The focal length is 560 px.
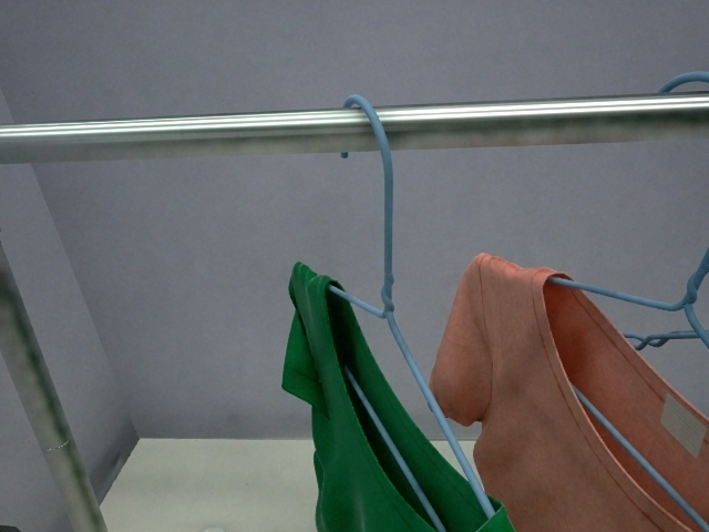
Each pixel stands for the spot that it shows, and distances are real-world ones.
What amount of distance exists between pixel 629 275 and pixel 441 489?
1.509 ft

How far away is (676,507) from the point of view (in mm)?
337

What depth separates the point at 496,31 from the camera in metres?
0.551

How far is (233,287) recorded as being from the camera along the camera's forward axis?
728mm

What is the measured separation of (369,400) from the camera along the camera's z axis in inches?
15.82

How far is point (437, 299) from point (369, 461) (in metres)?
0.359

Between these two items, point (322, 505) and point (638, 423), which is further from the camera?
point (322, 505)

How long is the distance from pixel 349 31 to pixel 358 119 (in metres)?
0.371

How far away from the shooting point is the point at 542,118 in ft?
0.744

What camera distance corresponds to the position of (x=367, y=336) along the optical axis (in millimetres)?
742

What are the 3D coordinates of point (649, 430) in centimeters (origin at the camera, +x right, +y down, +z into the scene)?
(18.3, 10.2, 34.8)

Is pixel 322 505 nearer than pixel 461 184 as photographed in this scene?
Yes

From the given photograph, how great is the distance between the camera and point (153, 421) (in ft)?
2.827

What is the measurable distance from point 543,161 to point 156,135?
46.4 cm

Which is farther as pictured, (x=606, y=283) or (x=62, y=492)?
(x=606, y=283)

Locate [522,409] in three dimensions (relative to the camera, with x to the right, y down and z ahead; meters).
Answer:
(0.134, 0.114, 0.447)

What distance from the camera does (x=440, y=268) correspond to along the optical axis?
0.682m
